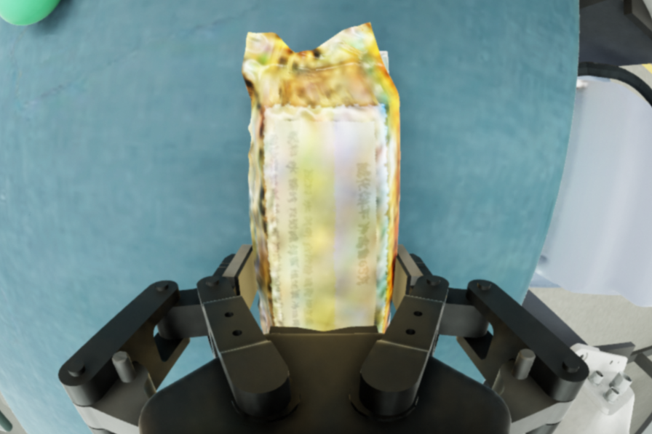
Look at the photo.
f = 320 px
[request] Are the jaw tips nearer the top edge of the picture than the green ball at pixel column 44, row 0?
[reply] no
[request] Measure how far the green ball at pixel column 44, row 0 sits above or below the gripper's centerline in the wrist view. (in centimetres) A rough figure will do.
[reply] up 17
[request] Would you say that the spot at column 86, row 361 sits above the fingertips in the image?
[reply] no
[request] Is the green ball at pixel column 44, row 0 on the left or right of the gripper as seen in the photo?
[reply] left
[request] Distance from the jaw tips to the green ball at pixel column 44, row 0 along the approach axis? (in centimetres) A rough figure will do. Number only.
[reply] 2
